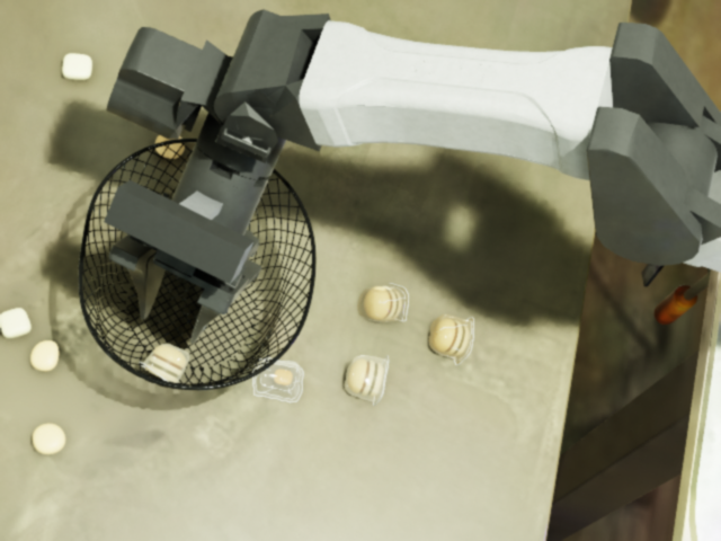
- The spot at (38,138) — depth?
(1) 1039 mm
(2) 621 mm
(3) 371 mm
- (1) 1039 mm
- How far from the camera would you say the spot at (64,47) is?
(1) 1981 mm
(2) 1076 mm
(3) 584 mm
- (2) 1076 mm
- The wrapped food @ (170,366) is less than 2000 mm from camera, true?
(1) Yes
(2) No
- (1) Yes
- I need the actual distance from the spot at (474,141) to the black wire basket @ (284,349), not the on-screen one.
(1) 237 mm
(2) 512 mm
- (1) 237 mm
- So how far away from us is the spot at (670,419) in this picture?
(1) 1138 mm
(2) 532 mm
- (1) 1138 mm
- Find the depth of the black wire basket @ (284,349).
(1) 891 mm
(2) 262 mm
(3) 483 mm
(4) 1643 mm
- (1) 891 mm
